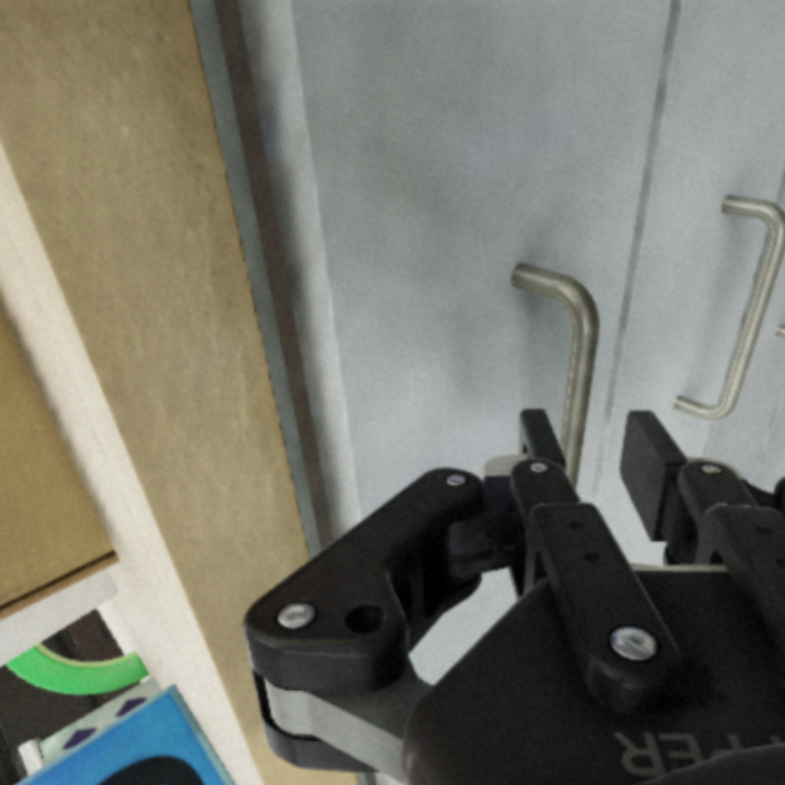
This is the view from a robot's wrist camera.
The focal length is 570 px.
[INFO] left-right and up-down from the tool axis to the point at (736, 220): right 94 mm, then up 51 mm
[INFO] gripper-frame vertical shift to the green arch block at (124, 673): down 260 mm
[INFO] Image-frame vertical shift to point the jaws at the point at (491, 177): up
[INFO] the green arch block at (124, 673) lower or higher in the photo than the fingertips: lower
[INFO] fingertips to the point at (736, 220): 180 mm
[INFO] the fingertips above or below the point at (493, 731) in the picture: above
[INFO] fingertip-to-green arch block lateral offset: left 287 mm
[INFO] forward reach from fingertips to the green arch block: 149 mm
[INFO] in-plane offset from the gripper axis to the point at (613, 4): right 5 mm, then up 113 mm
